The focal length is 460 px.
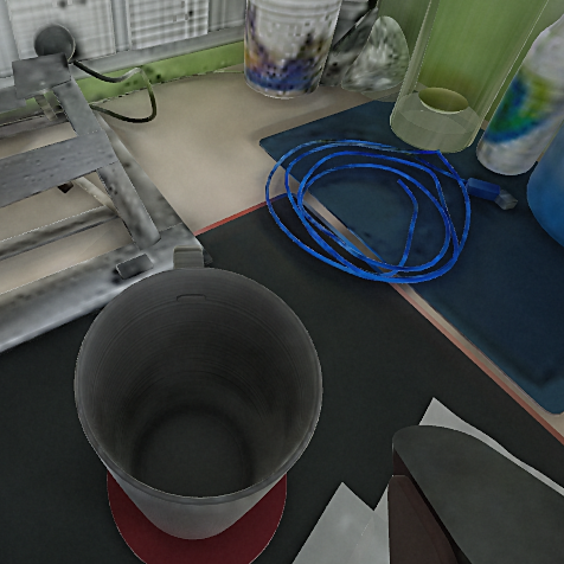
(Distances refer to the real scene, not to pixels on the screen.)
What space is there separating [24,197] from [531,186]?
0.39 meters

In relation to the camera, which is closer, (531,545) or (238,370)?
(531,545)

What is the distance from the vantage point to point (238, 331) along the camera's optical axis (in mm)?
213

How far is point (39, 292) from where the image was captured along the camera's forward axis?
0.927ft

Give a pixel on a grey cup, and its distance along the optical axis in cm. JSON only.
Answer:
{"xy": [167, 410], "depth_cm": 25.3}

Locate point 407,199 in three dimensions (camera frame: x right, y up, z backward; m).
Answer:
(0.096, 0.073, -0.401)

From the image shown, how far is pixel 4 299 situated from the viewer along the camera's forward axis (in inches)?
10.81

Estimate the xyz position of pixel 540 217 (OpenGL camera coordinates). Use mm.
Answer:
(187, 56, -391)

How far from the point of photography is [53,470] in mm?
232

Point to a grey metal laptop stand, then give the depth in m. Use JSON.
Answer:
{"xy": [12, 319], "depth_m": 0.268}

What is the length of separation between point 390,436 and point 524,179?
0.28 m

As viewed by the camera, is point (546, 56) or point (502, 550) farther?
point (546, 56)

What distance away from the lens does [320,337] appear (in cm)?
30.7

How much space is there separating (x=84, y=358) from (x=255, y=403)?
0.10 metres

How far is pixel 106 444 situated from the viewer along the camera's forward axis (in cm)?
17.7

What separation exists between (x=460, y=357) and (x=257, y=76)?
0.32 metres

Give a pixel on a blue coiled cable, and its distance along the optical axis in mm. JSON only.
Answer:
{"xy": [473, 188], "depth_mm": 409}

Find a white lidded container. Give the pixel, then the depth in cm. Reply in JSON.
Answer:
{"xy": [282, 42], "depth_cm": 41.7}

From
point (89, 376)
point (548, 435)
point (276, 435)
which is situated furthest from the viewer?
point (548, 435)

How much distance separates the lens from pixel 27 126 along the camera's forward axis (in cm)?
38.2

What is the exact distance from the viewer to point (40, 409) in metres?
0.25
